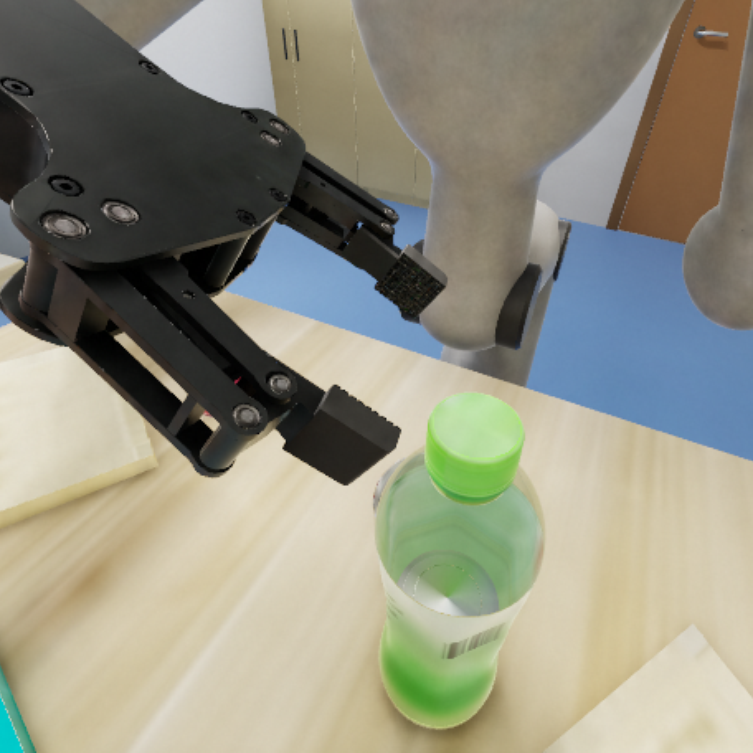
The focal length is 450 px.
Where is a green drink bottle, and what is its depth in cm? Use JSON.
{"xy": [430, 537], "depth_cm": 14.1}
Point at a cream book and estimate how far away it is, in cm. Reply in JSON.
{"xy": [27, 412], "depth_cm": 38.0}
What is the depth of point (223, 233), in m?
0.10
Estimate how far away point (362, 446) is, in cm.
9.3
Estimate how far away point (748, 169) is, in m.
0.36
